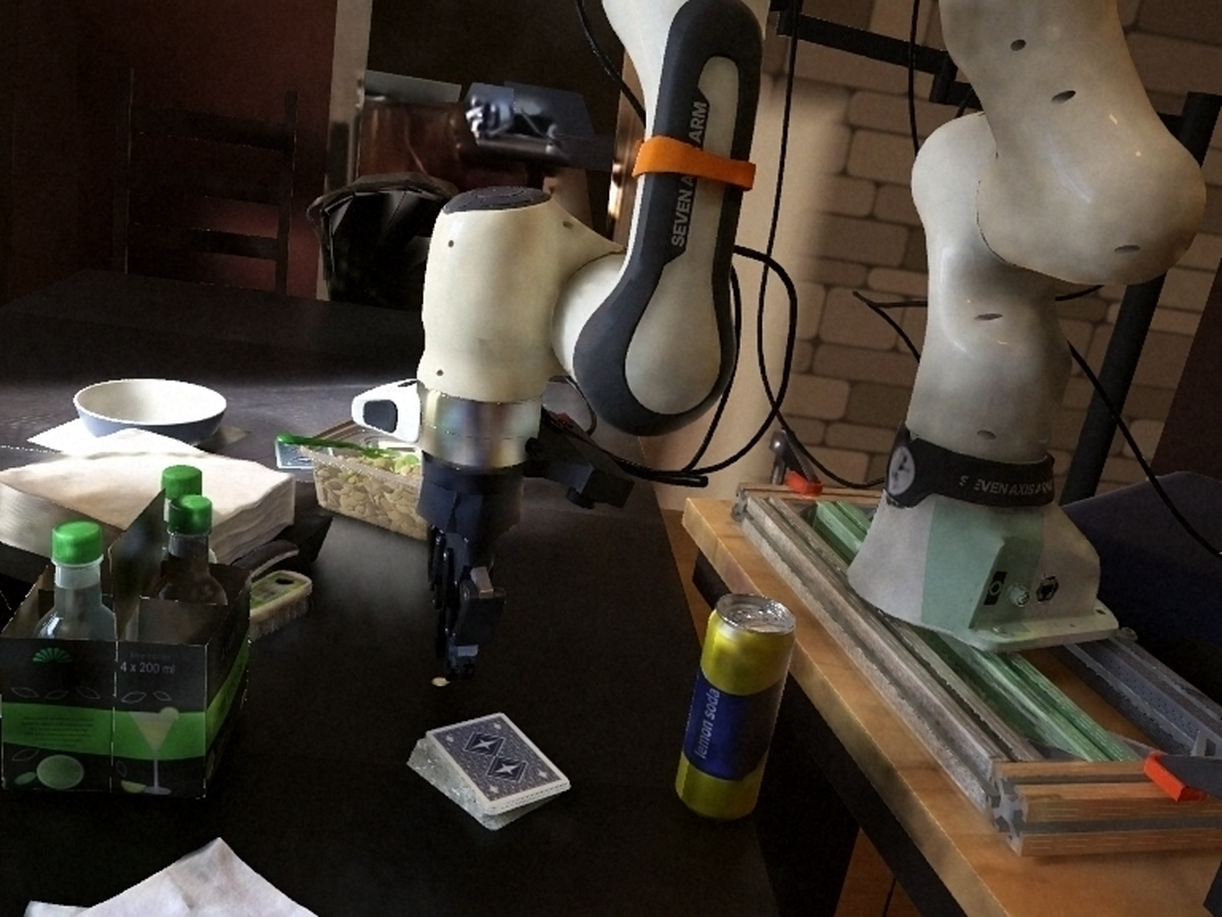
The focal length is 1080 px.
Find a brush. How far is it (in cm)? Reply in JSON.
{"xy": [291, 589], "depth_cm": 87.2}
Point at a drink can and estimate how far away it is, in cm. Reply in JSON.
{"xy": [754, 631], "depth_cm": 67.0}
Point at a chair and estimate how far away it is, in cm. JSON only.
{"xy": [280, 258], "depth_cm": 259.0}
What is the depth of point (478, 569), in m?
0.750
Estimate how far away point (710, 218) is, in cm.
63.6
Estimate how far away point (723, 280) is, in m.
0.648
